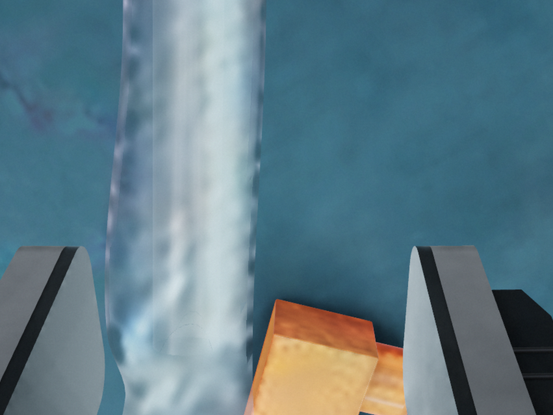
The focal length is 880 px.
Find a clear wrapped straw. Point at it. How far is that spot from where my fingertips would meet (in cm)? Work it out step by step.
Where the fingertips would meet: pixel (249, 339), depth ≈ 10.1 cm
Clear wrapped straw: pixel (214, 125), depth ≈ 13.6 cm
Ahead = object depth - fingertip depth = 13.6 - 10.1 = 3.5 cm
Right of the fingertips ≈ -0.8 cm
Down from the fingertips ≈ -3.0 cm
Total distance = √(ahead² + right² + down²) = √(3.5² + (-0.8)² + (-3.0)²) = 4.7 cm
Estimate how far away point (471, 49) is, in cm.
30.0
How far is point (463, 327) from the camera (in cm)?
8.5
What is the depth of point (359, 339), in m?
0.317
